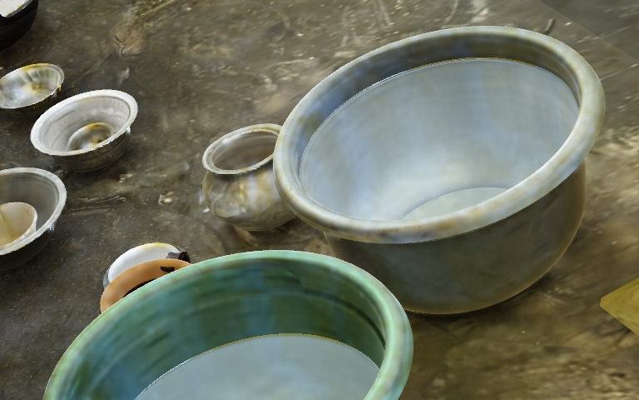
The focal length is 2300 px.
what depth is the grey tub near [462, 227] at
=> 9.6ft
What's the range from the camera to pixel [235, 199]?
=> 10.9ft
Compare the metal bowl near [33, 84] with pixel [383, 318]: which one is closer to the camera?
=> Pixel [383, 318]
